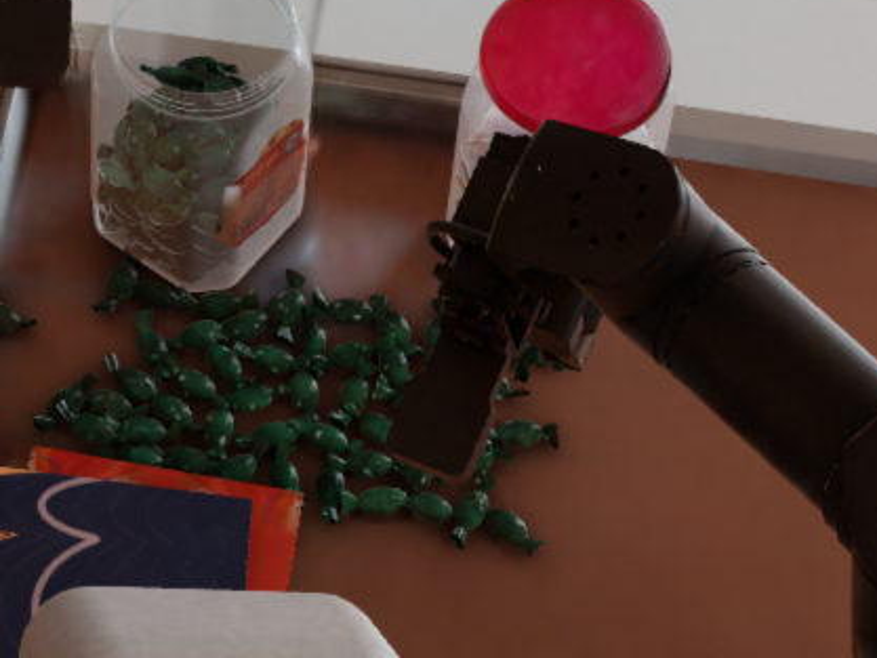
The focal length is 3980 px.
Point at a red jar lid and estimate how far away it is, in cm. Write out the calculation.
Location: (600, 55)
Endpoints: (479, 52), (672, 57)
Size in pixels = sqrt((672 - 479)**2 + (57 - 52)**2) = 193 px
Real size ~ 11.3 cm
Depth = focal length * real size / size in pixels = 3980 * 11.3 / 193 = 233.0 cm
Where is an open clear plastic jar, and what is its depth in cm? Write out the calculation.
Location: (148, 141)
Endpoints: (90, 120), (309, 120)
Size in pixels = 309 - 90 = 219 px
Real size ~ 12.9 cm
Depth = focal length * real size / size in pixels = 3980 * 12.9 / 219 = 234.4 cm
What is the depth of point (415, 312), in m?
2.45
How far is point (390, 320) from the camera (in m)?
2.43
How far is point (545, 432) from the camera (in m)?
2.40
